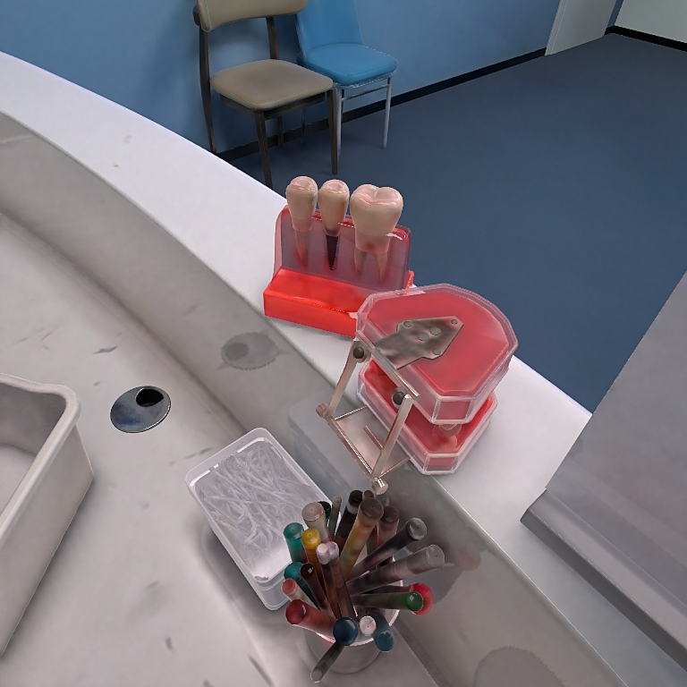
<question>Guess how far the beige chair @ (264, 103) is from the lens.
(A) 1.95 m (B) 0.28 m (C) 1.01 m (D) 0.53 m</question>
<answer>(A) 1.95 m</answer>
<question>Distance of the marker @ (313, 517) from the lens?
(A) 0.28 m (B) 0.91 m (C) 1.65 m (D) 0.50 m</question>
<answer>(A) 0.28 m</answer>
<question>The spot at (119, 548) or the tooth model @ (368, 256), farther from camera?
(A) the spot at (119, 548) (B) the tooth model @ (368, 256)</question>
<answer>(A) the spot at (119, 548)</answer>
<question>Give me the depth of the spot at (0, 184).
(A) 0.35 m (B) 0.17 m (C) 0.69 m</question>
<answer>(C) 0.69 m</answer>
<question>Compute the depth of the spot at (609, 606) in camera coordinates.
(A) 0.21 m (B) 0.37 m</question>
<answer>(A) 0.21 m</answer>
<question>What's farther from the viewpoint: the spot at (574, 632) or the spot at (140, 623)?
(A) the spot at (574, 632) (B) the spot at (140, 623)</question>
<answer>(B) the spot at (140, 623)</answer>
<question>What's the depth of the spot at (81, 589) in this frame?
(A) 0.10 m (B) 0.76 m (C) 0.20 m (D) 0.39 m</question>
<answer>(D) 0.39 m</answer>
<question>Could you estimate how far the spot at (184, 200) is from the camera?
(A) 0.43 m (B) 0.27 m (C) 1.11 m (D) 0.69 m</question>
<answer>(A) 0.43 m</answer>
